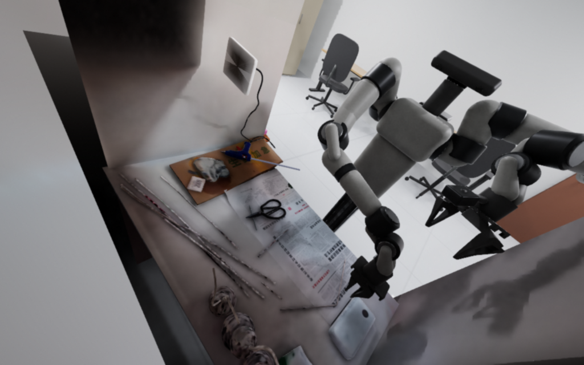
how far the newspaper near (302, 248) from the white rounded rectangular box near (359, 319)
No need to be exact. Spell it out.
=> twenty-five centimetres
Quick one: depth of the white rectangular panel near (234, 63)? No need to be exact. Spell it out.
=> forty-nine centimetres
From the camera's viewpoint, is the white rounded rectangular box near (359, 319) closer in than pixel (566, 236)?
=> no
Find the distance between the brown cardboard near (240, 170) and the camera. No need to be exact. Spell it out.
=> eighty-one centimetres
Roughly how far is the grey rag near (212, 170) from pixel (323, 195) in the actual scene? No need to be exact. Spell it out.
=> one hundred fifty-one centimetres
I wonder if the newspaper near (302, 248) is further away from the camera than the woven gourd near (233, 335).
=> yes
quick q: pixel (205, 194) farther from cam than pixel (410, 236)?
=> no
